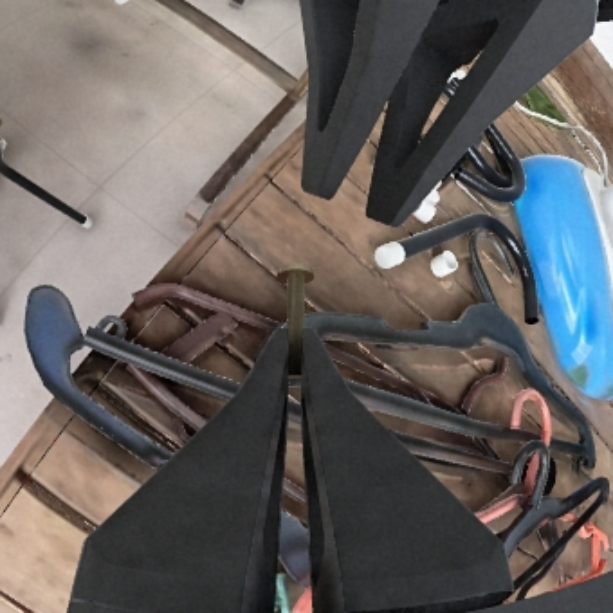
Prompt: Depth to the maroon hanger at (193, 343), please.
Response: 184 mm.

Prompt: Based on this photo, what's the distance between point (401, 105) and the maroon hanger at (193, 343)?
Response: 129 mm.

Prompt: Estimate how far from the lens the lone short black hook at (462, 228) is.
Response: 302 mm.

Prompt: I need to know: is the dark blue hanger at (58, 316) nearer the camera than point (422, 219) is? Yes or no?
Response: Yes.

Prompt: the depth at point (401, 105)?
Response: 110 mm.

